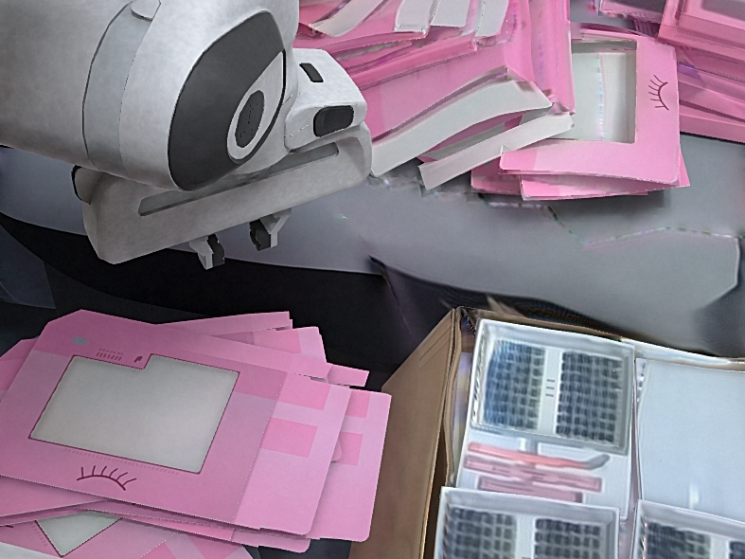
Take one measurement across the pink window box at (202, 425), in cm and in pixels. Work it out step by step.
True span ≈ 30.3 cm
Edges: (10, 385), (333, 453)
Span in pixels = √((333 − 10)² + (453 − 385)²) = 330 px
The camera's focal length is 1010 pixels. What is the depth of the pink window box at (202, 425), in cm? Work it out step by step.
Distance from the camera = focal length × true span / span in pixels = 1010 × 30.3 / 330 = 92.7 cm
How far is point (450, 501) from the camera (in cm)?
87.0
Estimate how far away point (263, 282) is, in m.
1.03
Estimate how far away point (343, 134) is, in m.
0.70
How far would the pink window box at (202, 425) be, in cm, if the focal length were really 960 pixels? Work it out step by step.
Distance from the camera = focal length × true span / span in pixels = 960 × 30.3 / 330 = 88.1 cm
